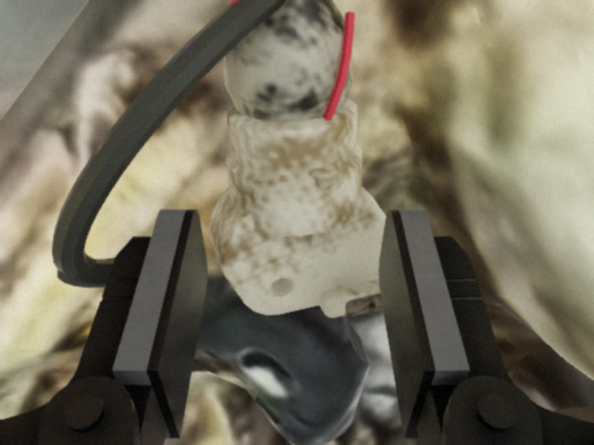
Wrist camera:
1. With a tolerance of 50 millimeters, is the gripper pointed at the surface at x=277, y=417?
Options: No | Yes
No
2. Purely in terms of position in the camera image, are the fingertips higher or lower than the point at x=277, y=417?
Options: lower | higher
higher
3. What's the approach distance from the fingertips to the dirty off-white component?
16 millimeters
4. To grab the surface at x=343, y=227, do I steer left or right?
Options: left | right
right
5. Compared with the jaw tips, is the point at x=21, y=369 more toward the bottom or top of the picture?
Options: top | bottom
bottom
